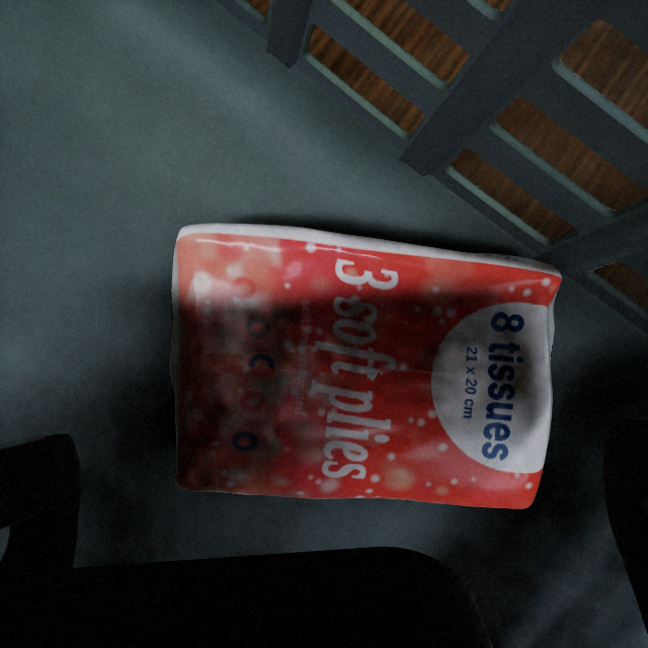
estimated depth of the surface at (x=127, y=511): 16 cm
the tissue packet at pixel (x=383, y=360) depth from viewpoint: 14 cm
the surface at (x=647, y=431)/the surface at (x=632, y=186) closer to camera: the surface at (x=647, y=431)
